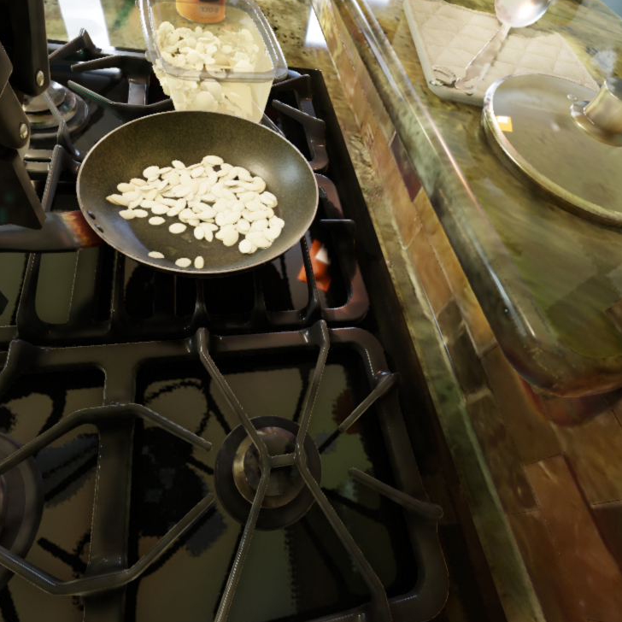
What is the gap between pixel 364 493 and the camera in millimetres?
324

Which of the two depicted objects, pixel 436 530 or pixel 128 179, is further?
pixel 128 179

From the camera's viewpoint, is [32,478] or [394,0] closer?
[32,478]

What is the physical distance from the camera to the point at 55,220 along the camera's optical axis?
29.2 centimetres

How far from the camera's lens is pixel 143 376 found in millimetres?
338

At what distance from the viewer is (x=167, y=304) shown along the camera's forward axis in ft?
1.134

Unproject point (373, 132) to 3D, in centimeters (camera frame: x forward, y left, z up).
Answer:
(55.3, -9.0, 25.5)

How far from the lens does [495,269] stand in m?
0.257

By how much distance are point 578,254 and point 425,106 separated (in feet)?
0.582

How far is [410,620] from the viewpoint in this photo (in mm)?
261

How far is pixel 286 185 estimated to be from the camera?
393 mm

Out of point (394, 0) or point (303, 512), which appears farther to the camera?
point (394, 0)

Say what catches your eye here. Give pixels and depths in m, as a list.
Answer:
- black pan (265,145): 0.400 m
- stove grate (85,274): 0.345 m
- clear container (193,86): 0.390 m
- pan lid (560,149): 0.300 m

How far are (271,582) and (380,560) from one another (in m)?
0.084

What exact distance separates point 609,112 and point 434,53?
0.549ft

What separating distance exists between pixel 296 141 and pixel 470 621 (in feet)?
1.812

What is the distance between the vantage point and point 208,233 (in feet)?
1.163

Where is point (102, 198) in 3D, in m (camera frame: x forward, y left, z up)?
(0.338, 0.180, 0.098)
